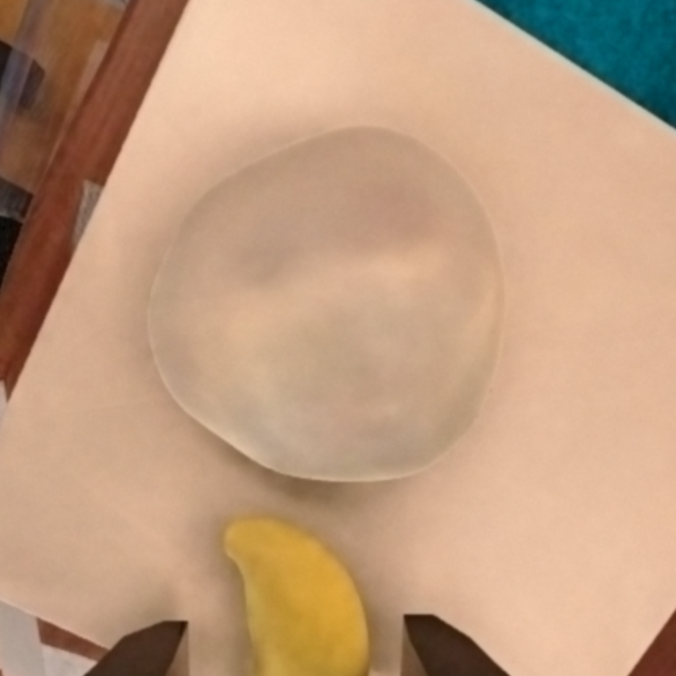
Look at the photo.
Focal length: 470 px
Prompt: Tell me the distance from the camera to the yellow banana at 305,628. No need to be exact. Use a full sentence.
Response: The depth of the yellow banana at 305,628 is 8 centimeters.

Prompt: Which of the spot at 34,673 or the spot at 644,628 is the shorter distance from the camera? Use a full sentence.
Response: Between the spot at 34,673 and the spot at 644,628, the one that comes first in depth is the spot at 644,628.

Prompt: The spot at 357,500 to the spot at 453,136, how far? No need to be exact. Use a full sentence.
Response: The actual distance between the spot at 357,500 and the spot at 453,136 is close to 7 centimeters.

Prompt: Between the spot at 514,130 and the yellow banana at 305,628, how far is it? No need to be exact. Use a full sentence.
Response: The distance of the yellow banana at 305,628 from the spot at 514,130 is about 10 centimeters.

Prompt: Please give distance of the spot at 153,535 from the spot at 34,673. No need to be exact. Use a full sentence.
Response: The distance separating the spot at 153,535 and the spot at 34,673 is roughly 18 centimeters.

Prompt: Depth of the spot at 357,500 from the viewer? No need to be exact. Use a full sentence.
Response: From where the picture was taken, the spot at 357,500 is about 10 centimeters away.

